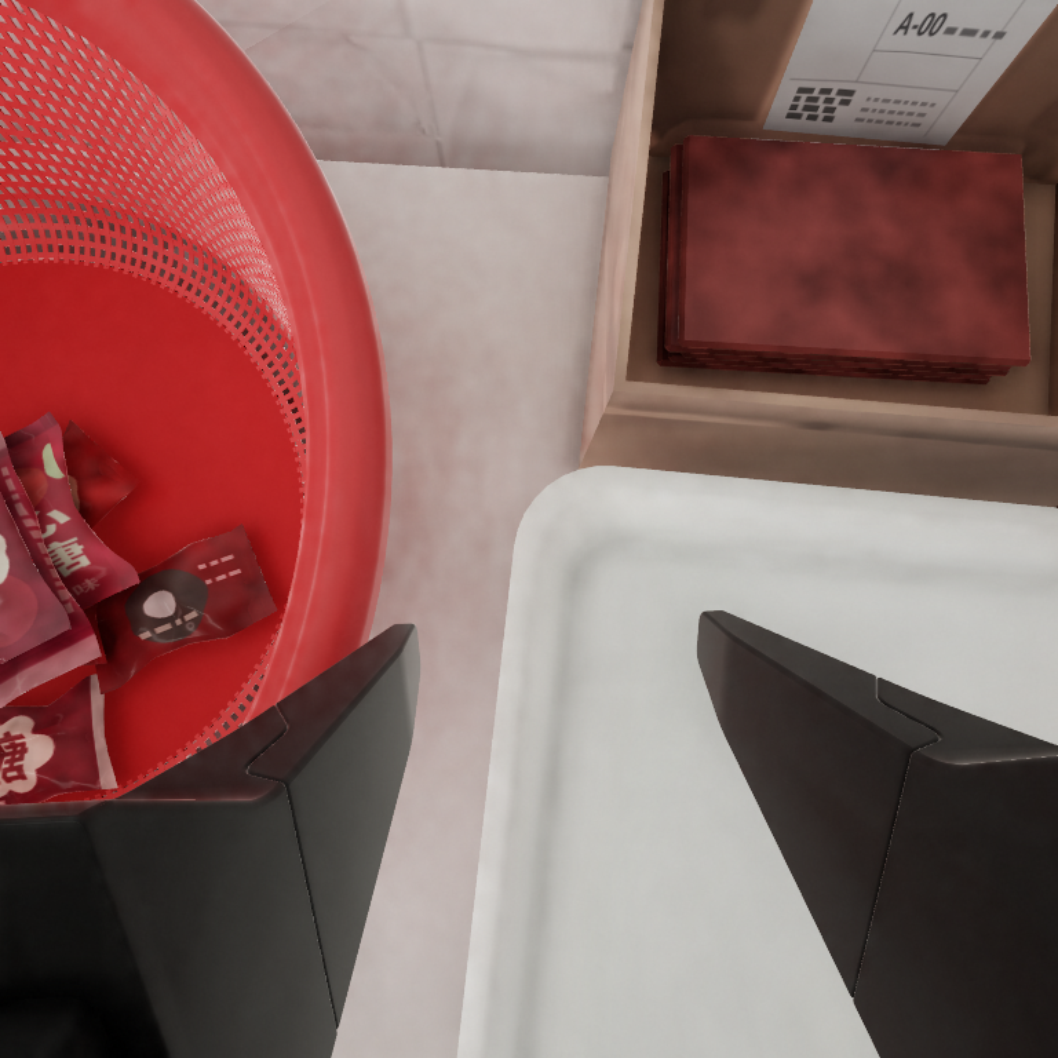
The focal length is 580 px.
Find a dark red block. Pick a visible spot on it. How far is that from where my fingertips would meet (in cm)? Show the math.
Where the fingertips would meet: at (559, 644), depth ~ 11.0 cm
Dark red block: at (813, 273), depth ~ 23.2 cm
Forward = object depth - fingertip depth = 23.2 - 11.0 = 12.2 cm
Right of the fingertips ~ 10.8 cm
Down from the fingertips ~ -12.5 cm
Straight-line distance = sqrt(forward**2 + right**2 + down**2) = sqrt(12.2**2 + 10.8**2 + (-12.5)**2) = 20.5 cm
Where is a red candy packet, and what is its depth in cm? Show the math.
Location: (222, 606)
Edge pixels: (101, 640), (260, 567)
Size in the image = sqrt((260 - 101)**2 + (640 - 567)**2) = 175 px
Real size ~ 6.7 cm
Distance = focal length * real size / size in the image = 580 * 6.7 / 175 = 22.2 cm
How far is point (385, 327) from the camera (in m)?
0.257
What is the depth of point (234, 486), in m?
0.241
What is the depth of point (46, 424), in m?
0.223
